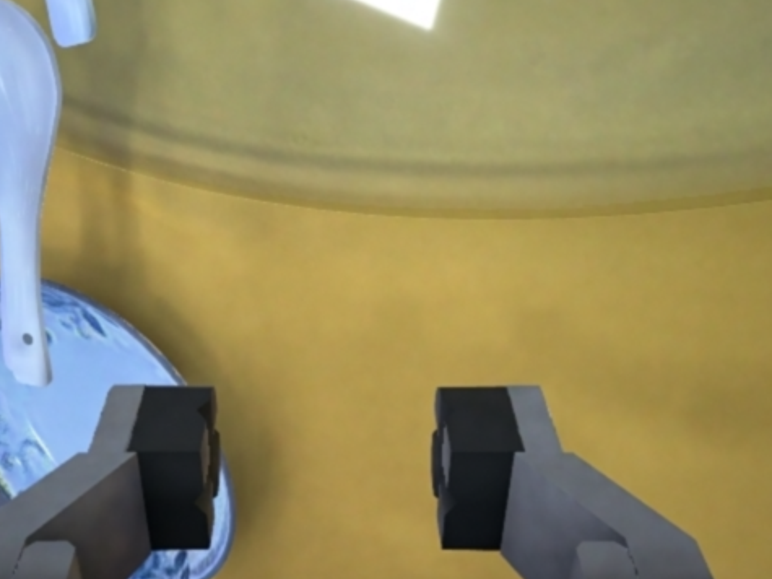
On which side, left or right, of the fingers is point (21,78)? In the photo, point (21,78) is found to the left of the gripper.
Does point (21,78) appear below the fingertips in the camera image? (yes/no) No.
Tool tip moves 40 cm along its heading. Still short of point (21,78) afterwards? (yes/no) no
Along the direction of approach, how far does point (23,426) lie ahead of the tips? Point (23,426) lies ahead of the gripper tips, along the gripper axis, by 24.9 cm.
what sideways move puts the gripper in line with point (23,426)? Relative to the jaws, the side-to-side position of point (23,426) is 14.9 cm to the left.
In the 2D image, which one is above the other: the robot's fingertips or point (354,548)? The robot's fingertips appear above point (354,548) in the 2D image.
